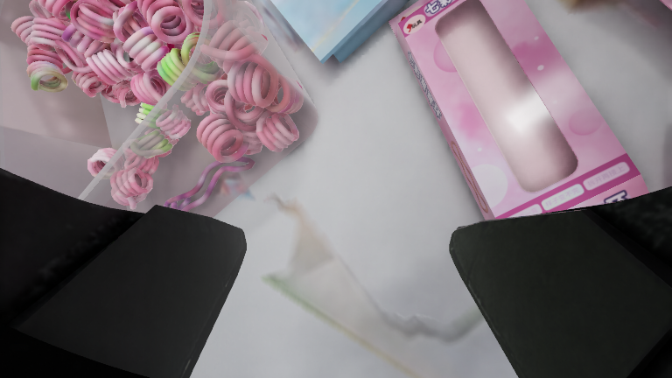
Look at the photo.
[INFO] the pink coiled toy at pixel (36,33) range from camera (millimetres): 316
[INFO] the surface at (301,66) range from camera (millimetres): 292
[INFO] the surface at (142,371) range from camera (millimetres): 54
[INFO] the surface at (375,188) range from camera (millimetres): 236
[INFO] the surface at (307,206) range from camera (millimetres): 266
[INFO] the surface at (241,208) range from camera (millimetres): 307
